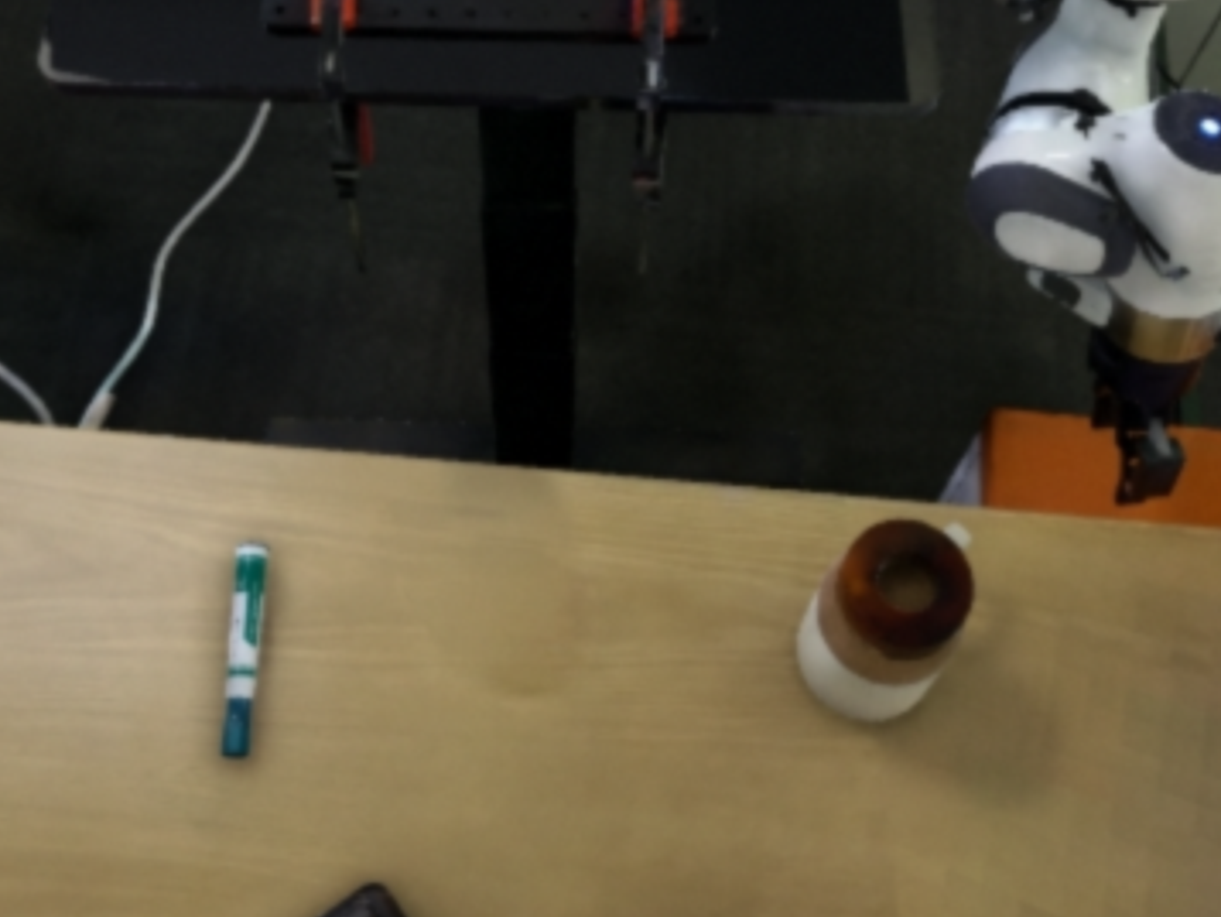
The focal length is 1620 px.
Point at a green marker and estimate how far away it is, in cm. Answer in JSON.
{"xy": [247, 556], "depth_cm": 102.0}
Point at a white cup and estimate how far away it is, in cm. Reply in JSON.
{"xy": [856, 672], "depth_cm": 93.7}
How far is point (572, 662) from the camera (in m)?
1.02
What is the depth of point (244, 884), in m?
0.94
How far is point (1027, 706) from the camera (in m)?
1.02
